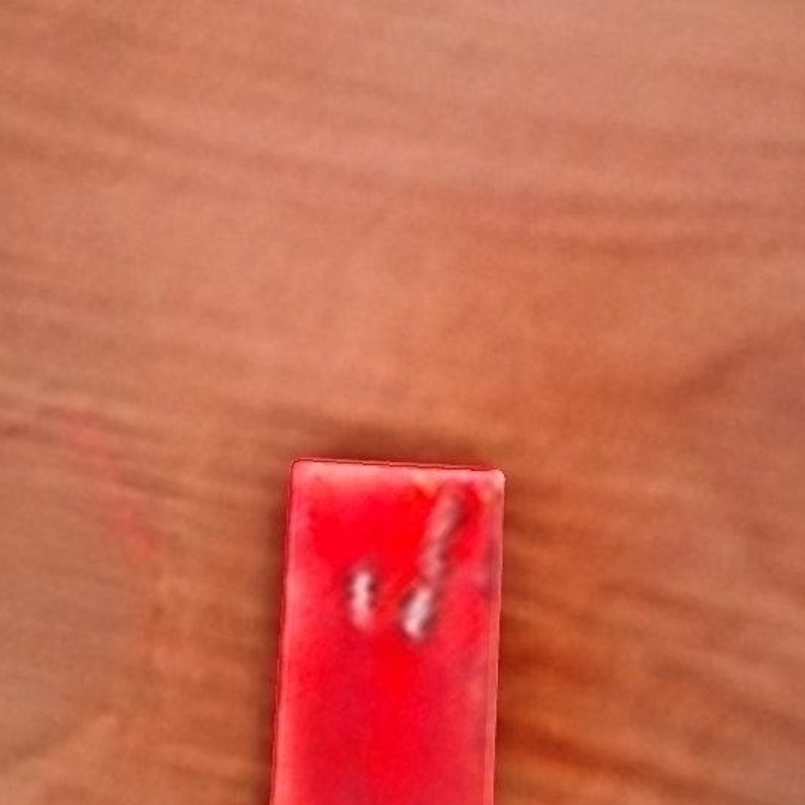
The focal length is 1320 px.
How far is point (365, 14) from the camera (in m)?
0.192
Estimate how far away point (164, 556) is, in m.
0.182
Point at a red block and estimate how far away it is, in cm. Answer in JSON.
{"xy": [394, 592], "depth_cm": 16.4}
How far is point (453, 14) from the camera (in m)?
0.191
